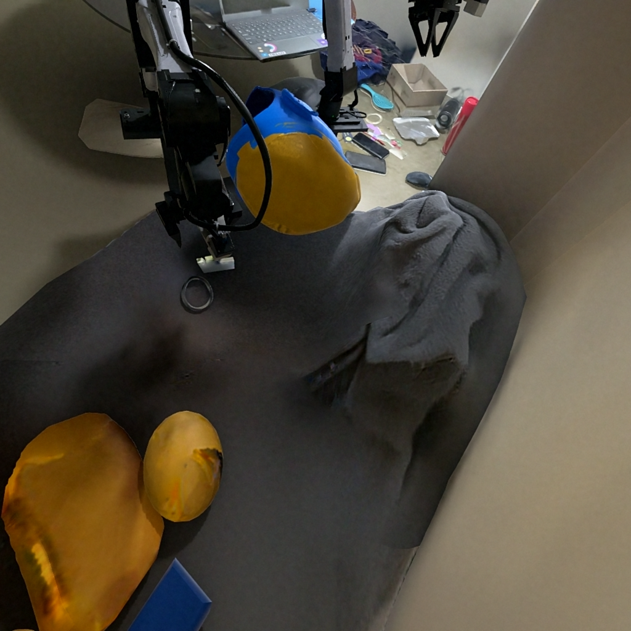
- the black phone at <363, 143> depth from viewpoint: 155.5 cm
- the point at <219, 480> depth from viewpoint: 62.4 cm
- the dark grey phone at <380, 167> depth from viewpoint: 150.7 cm
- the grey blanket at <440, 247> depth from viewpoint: 72.2 cm
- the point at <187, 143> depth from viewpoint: 51.5 cm
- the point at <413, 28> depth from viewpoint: 76.4 cm
